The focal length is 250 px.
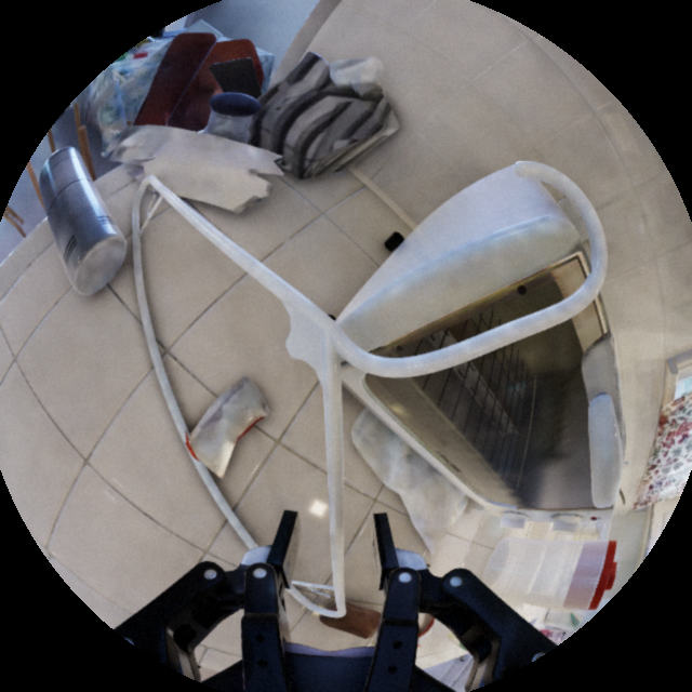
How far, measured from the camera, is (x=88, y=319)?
0.12m

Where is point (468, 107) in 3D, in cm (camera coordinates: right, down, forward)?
(15.0, -29.1, 18.4)

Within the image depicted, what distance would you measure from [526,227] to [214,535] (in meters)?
0.25

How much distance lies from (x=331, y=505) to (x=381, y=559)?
0.111 ft

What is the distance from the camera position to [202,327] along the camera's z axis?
173mm

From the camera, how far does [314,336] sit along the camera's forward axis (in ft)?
0.30

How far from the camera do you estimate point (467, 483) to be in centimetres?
22.1

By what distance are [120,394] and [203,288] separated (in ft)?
0.35

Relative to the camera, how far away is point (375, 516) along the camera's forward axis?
10.2 cm

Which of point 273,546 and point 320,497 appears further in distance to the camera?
point 320,497

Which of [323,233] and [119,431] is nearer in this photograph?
[119,431]

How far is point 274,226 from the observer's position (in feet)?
0.76

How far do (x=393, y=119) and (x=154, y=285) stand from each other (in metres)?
0.33

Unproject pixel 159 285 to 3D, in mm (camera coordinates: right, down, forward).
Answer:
(-149, -48, 160)

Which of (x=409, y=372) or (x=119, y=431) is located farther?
(x=119, y=431)

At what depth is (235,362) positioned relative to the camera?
181 mm

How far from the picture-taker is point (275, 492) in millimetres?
168
